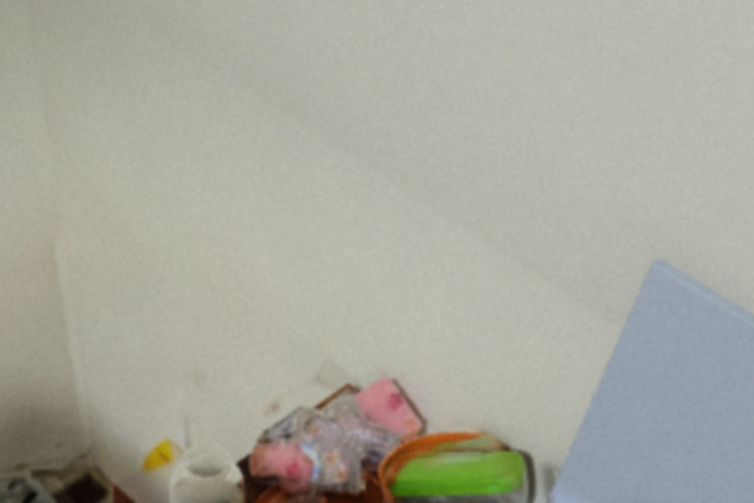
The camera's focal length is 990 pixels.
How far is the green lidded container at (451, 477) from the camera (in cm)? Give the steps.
Real size ~ 15.1 cm
Edges: (385, 481), (528, 481)
Size in pixels = 528 - 385 = 143 px
Depth = focal length * real size / size in pixels = 990 * 15.1 / 143 = 104.5 cm
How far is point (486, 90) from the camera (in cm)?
89.3
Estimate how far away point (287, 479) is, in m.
1.11
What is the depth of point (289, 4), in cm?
100.5
